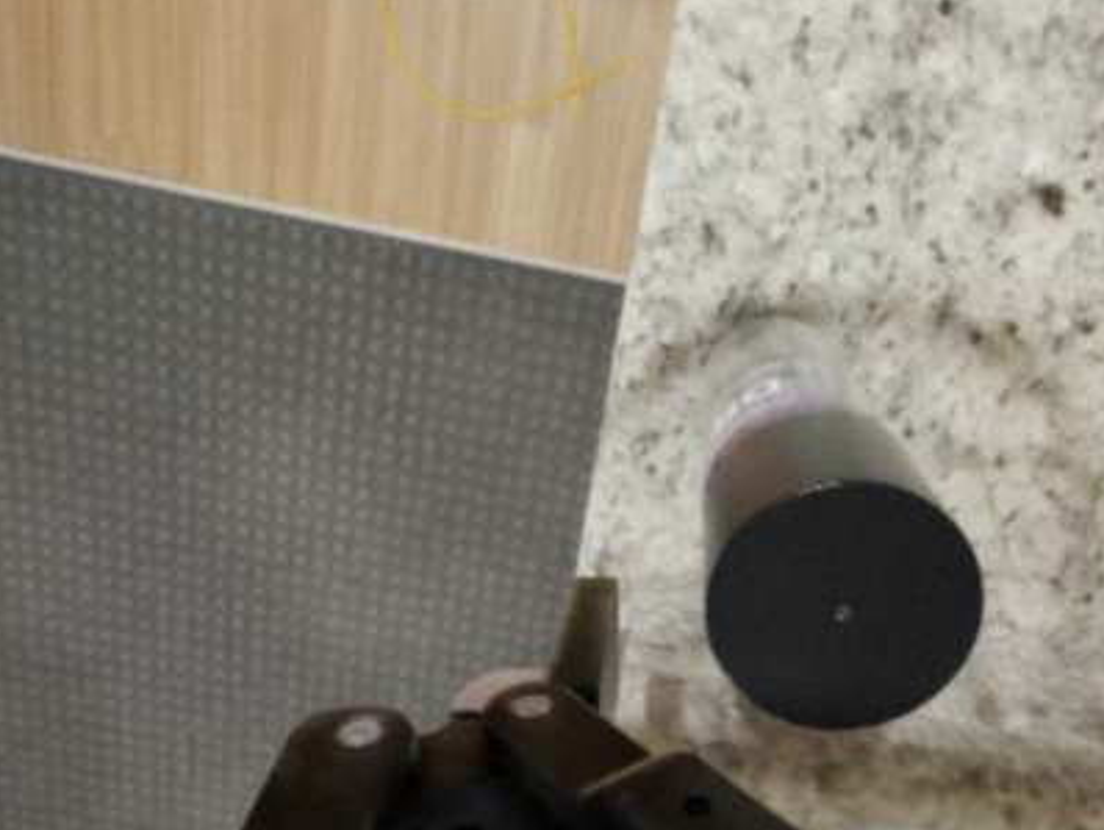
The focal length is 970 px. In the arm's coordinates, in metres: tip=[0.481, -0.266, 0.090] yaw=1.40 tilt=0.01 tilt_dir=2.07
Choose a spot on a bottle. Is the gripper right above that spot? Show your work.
Bottle: pixel (791, 359)
Going straight down, the gripper lands at: (862, 592)
Gap right in the image ≈ -0.005 m
Gap up in the image ≈ 0.021 m
Image right, in the arm's axes = (cos(yaw), sin(yaw)) = (cos(1.40), sin(1.40)) = (0.170, 0.985)
Image up, in the arm's axes = (-sin(yaw), cos(yaw)) = (-0.985, 0.170)
Move = gap right · image right + gap up · image up = -0.005 · (0.170, 0.985) + 0.021 · (-0.985, 0.170) = (-0.022, -0.001) m
New position = tip + move = (0.481, -0.266) + (-0.022, -0.001) = (0.459, -0.267) m
Distance to move = √((-0.022)² + (-0.001)²) = 0.022 m
Lined up (within 0.02 m)? 0.022 ≥ 0.02, so no
